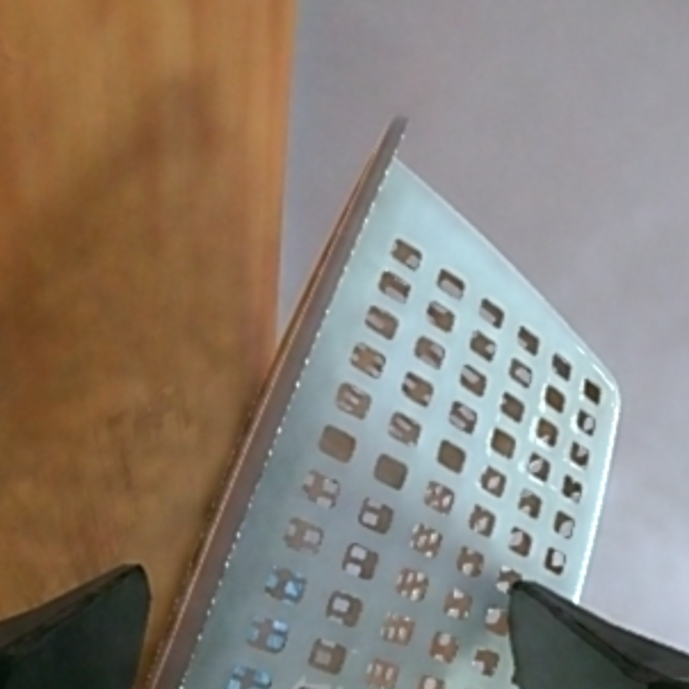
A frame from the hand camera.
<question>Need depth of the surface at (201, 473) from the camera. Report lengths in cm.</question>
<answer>33.1 centimetres</answer>
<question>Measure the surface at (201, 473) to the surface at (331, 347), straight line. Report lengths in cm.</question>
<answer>21.8 centimetres</answer>
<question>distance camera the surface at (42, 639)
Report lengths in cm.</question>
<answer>8.3 centimetres</answer>
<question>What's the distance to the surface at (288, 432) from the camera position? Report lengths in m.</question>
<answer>0.127 metres</answer>
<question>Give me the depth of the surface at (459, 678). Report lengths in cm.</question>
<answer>12.9 centimetres</answer>
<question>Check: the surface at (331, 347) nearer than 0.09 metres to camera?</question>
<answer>no</answer>
